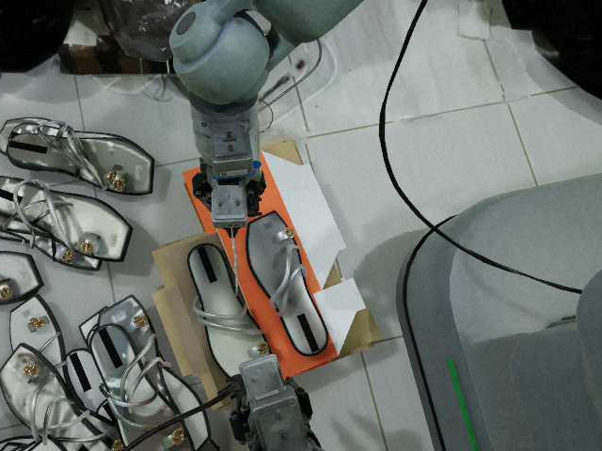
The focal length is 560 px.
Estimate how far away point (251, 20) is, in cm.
54.9
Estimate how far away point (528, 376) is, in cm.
50.8
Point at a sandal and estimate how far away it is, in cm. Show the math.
Pixel: (32, 370)
Edges: (18, 419), (66, 384)
Apparent size = sqrt((66 - 18)^2 + (419 - 384)^2) = 59 px
Real size: about 9.4 cm
Depth = focal length * real size / apparent size = 560 * 9.4 / 59 = 89.2 cm
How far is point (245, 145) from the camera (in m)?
0.571
